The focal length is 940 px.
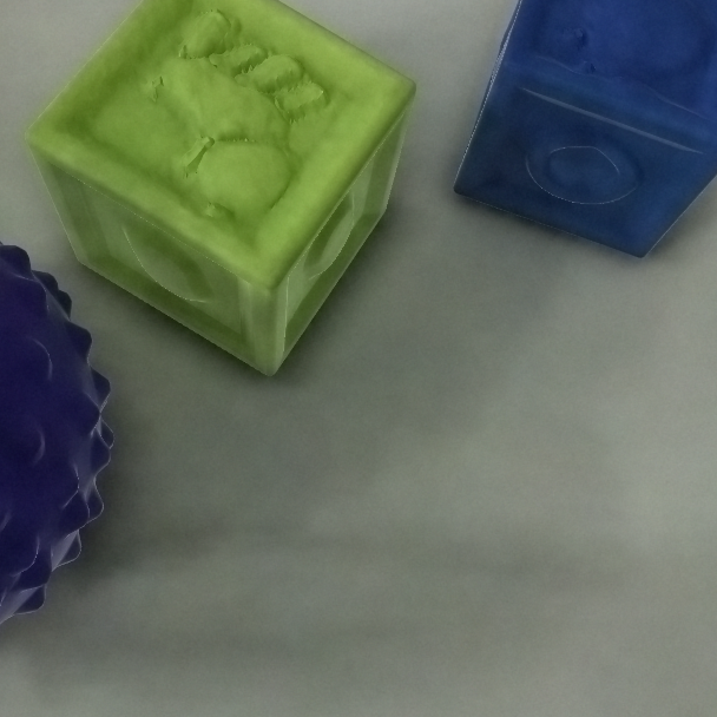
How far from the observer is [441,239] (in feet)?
0.781

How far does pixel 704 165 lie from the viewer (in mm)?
199

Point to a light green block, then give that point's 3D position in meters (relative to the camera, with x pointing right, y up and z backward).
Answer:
[209,171], at (-0.027, 0.034, -0.177)

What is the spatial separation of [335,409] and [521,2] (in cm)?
9.8

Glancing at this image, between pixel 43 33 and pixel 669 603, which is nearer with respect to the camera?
pixel 669 603

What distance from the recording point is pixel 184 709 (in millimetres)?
196

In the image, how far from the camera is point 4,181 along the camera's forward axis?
0.758 ft

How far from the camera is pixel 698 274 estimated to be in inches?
9.56

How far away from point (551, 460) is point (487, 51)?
115 millimetres

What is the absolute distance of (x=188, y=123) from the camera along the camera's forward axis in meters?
0.183

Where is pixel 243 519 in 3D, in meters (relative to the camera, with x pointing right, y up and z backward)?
(-0.025, -0.036, -0.210)

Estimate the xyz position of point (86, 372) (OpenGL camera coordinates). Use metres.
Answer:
(-0.048, -0.002, -0.169)

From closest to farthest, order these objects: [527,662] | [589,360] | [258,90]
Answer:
[258,90], [527,662], [589,360]

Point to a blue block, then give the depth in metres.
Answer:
(574, 140), 0.208 metres

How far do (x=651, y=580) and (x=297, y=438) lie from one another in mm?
89

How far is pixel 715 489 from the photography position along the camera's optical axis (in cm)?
22.3

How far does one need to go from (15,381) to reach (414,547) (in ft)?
0.326

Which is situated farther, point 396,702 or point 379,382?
point 379,382

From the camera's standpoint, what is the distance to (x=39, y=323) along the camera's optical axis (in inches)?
6.19
